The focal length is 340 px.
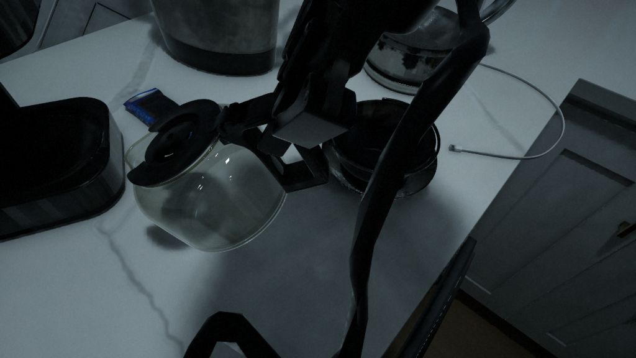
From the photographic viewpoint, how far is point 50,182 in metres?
0.313

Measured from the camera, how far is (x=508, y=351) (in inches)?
44.92

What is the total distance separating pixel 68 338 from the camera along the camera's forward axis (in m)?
0.273

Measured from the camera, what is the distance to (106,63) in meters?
0.505

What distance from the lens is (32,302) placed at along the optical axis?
0.288 meters

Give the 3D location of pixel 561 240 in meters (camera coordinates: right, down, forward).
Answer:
(0.563, 0.143, 0.777)

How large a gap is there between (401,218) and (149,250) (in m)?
0.256

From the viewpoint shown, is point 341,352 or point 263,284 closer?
point 341,352

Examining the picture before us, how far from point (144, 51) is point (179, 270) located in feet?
1.263

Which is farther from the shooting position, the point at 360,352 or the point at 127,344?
the point at 127,344

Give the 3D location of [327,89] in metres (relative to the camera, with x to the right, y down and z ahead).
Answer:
(0.004, -0.044, 0.164)

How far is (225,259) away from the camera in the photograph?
1.057 feet

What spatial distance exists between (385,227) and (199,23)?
1.149 ft

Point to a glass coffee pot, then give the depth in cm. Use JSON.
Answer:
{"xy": [176, 171], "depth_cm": 24.3}

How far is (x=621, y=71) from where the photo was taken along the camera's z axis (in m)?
0.572

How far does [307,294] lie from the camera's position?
1.004ft

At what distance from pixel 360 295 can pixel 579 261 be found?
0.937 metres

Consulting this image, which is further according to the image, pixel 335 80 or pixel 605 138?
pixel 605 138
